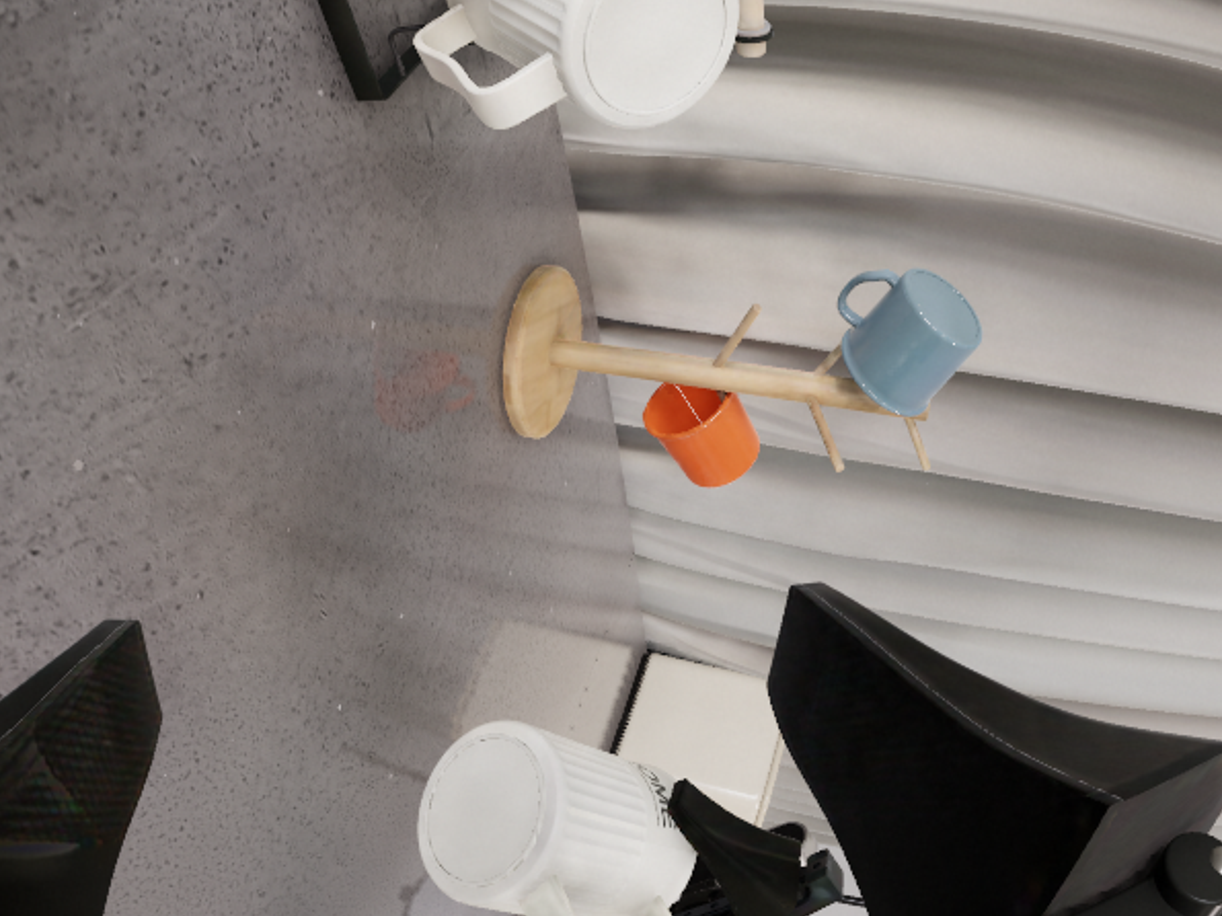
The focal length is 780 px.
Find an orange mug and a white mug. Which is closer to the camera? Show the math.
Orange mug: at (715, 440), depth ≈ 54.4 cm
White mug: at (565, 851), depth ≈ 24.7 cm
Depths: 24.7 < 54.4
Closer to the camera: white mug
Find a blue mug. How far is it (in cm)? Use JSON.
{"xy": [902, 372], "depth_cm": 42.8}
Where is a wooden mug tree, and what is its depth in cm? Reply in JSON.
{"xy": [553, 325], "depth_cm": 57.8}
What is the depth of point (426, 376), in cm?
44.4
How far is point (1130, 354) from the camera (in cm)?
46.3
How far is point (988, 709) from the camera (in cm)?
7.0
